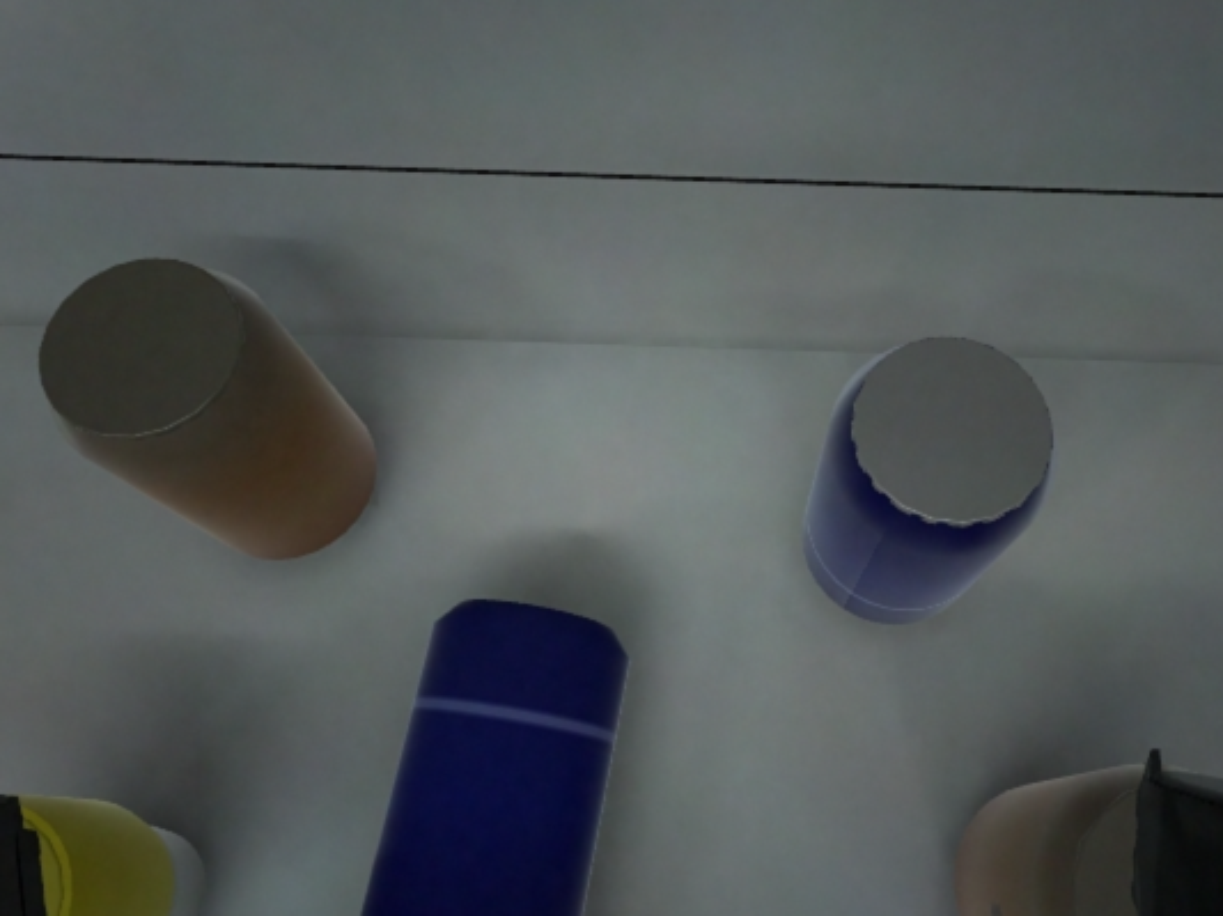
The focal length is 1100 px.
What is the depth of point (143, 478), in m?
0.31
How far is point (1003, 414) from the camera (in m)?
0.30
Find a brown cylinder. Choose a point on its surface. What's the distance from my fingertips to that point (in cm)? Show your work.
Where the fingertips would meet: at (589, 852), depth ≈ 9.4 cm
Brown cylinder: at (216, 409), depth ≈ 29.9 cm
Ahead = object depth − fingertip depth = 29.9 − 9.4 = 20.5 cm
Right of the fingertips ≈ -12.8 cm
Down from the fingertips ≈ -4.6 cm
Distance = √(ahead² + right² + down²) = √(20.5² + (-12.8)² + (-4.6)²) = 24.6 cm
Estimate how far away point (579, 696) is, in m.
0.33
